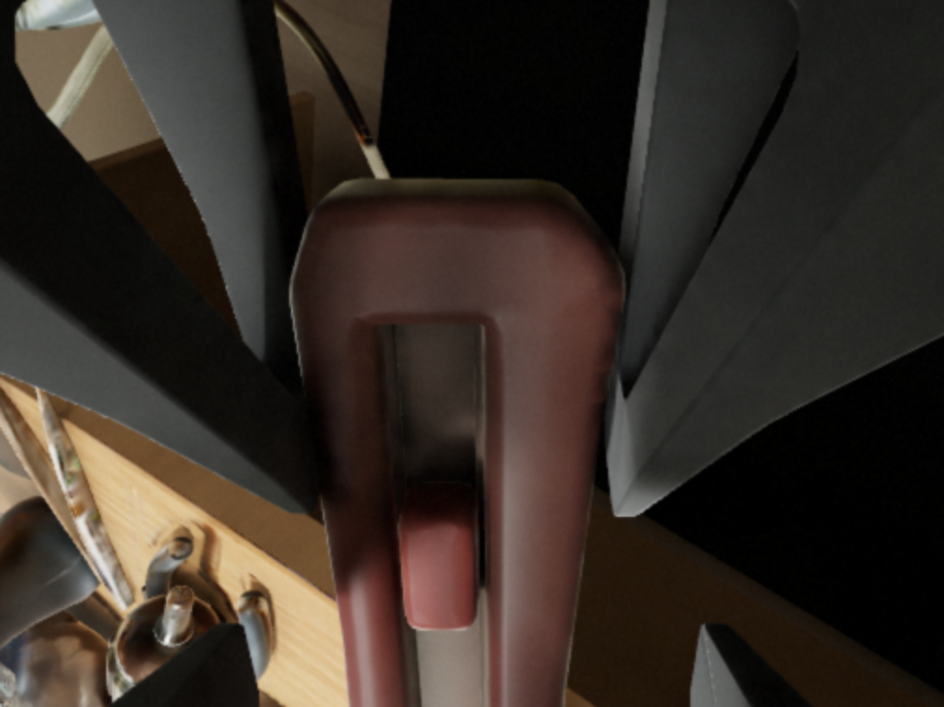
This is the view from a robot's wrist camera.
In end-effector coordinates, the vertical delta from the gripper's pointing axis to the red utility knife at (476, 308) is 4.3 centimetres up.
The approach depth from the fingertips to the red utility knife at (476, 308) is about 0.7 centimetres.
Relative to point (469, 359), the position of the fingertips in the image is lower.
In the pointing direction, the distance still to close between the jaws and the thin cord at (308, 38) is 31.7 centimetres.
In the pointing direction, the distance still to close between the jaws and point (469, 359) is 1.3 centimetres.
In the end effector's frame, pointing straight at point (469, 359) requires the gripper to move up.
